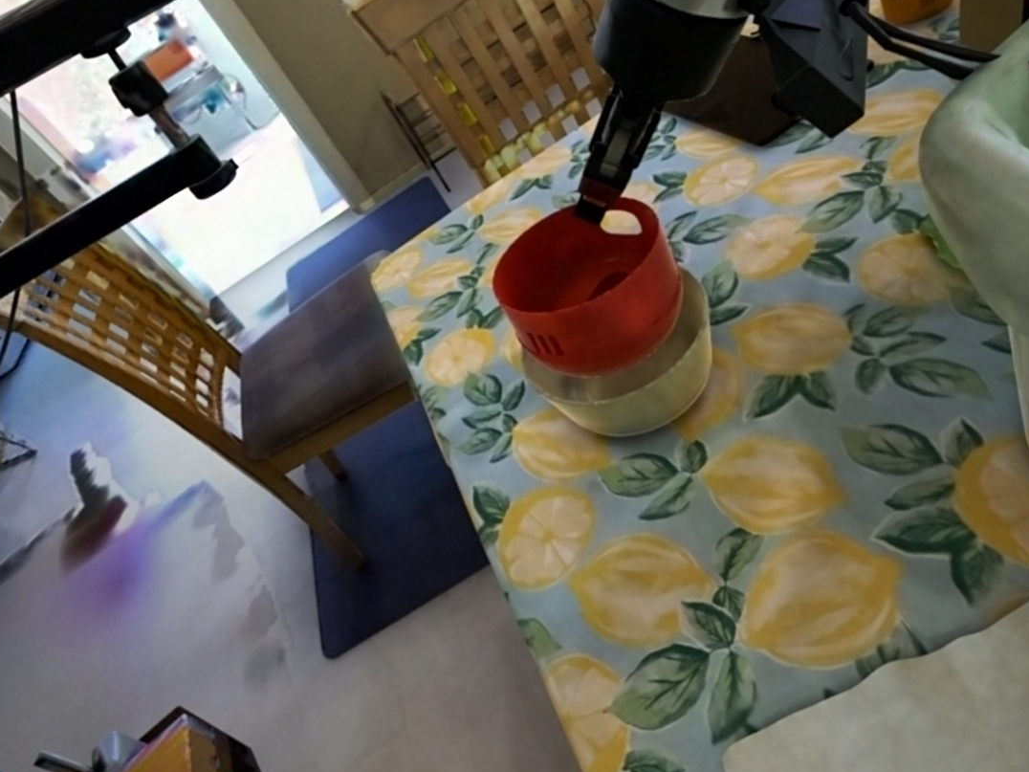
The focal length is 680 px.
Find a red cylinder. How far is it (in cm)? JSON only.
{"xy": [588, 274], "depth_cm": 52.0}
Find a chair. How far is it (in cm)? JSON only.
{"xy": [317, 404], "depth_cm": 124.7}
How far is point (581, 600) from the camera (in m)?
0.434
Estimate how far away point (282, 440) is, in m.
1.257
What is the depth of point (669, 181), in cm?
70.9
